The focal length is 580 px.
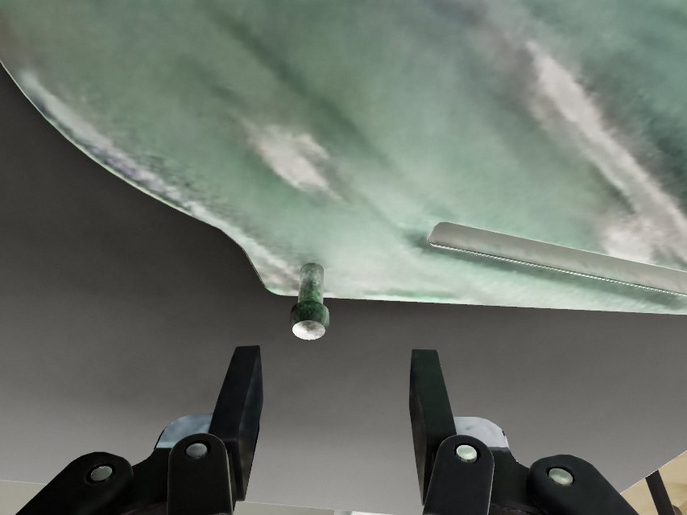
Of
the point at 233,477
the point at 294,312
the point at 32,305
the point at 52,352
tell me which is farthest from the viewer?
the point at 52,352

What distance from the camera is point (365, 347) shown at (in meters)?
0.240

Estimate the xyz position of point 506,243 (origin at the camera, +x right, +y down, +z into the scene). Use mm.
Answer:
(50, -4, 176)

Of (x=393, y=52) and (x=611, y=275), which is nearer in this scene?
(x=393, y=52)

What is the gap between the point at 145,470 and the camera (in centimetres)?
12.4

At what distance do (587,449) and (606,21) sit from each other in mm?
257

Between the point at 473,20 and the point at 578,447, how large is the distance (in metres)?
0.262

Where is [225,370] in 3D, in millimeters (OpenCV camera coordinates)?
(-51, 49, 254)

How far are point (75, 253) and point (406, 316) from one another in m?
0.122

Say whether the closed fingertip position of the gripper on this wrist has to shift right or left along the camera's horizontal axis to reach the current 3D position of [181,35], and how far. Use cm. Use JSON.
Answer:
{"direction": "left", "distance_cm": 3.2}

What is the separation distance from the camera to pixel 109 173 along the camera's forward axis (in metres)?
0.175

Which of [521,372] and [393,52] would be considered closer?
[393,52]

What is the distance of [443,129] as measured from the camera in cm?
13.8

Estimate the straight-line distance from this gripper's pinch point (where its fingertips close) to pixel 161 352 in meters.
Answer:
0.106

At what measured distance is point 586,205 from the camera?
6.12 inches

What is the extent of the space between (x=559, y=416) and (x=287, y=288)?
17.5cm

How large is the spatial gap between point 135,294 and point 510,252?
0.135 meters

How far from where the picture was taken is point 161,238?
19.4cm

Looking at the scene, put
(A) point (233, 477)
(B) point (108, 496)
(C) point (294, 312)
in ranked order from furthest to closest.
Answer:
(C) point (294, 312), (A) point (233, 477), (B) point (108, 496)

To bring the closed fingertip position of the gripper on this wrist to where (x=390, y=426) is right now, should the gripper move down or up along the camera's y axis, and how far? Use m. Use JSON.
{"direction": "down", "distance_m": 0.052}

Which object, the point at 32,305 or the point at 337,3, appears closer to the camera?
the point at 337,3

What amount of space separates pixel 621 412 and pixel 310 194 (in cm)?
21.4

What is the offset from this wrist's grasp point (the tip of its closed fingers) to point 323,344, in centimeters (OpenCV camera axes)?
(-0.6, 0.3, 7.1)

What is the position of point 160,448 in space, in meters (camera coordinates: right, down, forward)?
(-0.041, 0.043, 0.130)

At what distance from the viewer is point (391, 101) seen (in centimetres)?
13.3

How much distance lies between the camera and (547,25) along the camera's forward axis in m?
0.119

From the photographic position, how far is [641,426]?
0.291 m
